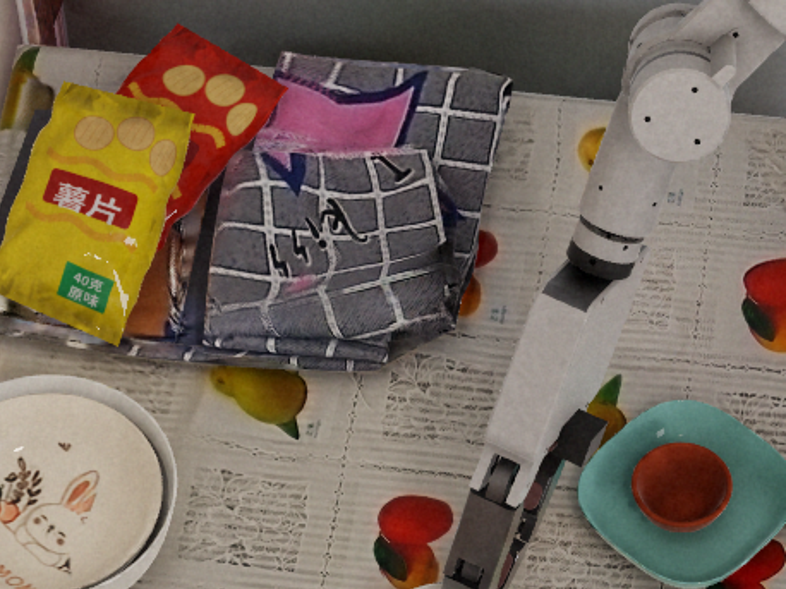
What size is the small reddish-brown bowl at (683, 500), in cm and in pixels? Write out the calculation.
Actual size ~ 7.5 cm
Opposite edges: (647, 451), (715, 519)
Apparent size = sqrt((715 - 647)**2 + (519 - 451)**2) = 96 px
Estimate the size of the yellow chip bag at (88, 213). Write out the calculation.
Actual size ~ 18.2 cm
Opposite edges: (52, 317), (129, 98)
Apparent size = sqrt((129 - 52)**2 + (317 - 98)**2) = 232 px
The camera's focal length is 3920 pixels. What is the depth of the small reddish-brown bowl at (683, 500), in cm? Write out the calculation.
Distance from the camera = focal length * actual size / apparent size = 3920 * 7.5 / 96 = 306.2 cm
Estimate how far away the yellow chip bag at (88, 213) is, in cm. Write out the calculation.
Distance from the camera = focal length * actual size / apparent size = 3920 * 18.2 / 232 = 307.5 cm
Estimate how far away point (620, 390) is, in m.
2.996
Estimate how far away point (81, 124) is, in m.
3.019
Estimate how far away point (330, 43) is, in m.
3.362
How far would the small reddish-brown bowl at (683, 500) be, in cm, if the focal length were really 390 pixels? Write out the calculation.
Distance from the camera = focal length * actual size / apparent size = 390 * 7.5 / 96 = 30.5 cm
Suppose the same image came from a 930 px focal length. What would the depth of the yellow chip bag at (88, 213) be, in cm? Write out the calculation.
Distance from the camera = focal length * actual size / apparent size = 930 * 18.2 / 232 = 73.0 cm
